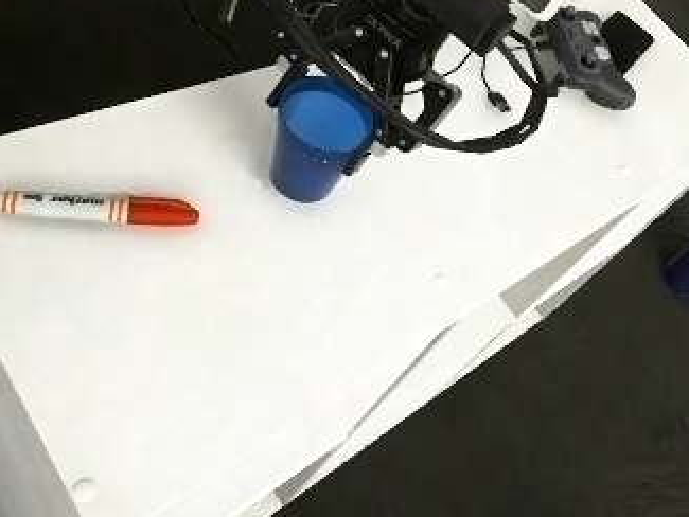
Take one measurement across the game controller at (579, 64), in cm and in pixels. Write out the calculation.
Physical span ≈ 7.3 cm
Endpoints: (553, 77), (608, 51)
Span in the image = √((608 − 553)² + (77 − 51)²) = 61 px
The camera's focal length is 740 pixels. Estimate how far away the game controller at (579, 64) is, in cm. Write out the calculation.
Distance from the camera = focal length × physical span / span in the image = 740 × 7.3 / 61 = 88.6 cm
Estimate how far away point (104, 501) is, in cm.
43.7
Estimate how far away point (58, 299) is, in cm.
49.6
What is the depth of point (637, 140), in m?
0.87
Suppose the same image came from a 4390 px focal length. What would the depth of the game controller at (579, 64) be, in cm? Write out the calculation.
Distance from the camera = focal length × physical span / span in the image = 4390 × 7.3 / 61 = 525.4 cm
